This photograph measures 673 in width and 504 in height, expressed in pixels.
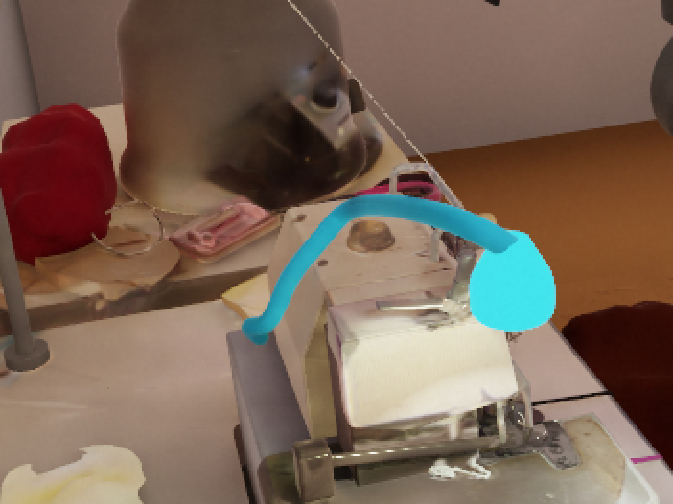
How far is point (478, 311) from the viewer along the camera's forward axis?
51.4 cm

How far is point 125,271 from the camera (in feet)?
3.825

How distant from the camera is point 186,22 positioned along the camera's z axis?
1.251 meters

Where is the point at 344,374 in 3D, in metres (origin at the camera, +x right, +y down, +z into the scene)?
(0.004, 0.068, 0.646)

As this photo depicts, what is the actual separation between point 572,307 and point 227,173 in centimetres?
135.6

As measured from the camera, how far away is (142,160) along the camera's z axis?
1345 millimetres

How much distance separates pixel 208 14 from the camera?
1.249m

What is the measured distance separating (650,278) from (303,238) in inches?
76.62

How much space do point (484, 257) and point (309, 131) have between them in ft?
2.706

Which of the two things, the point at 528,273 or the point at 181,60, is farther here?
the point at 181,60

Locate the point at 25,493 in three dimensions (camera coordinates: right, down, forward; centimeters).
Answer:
(-22.1, 17.2, 83.9)

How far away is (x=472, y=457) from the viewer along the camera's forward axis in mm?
705

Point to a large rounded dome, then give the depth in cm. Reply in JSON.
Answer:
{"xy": [186, 85], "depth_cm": 126.5}

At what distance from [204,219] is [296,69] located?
0.194 metres

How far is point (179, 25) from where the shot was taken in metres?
1.253

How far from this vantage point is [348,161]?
53.78 inches

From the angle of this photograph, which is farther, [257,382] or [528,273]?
[257,382]

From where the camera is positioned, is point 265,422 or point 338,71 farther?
point 338,71
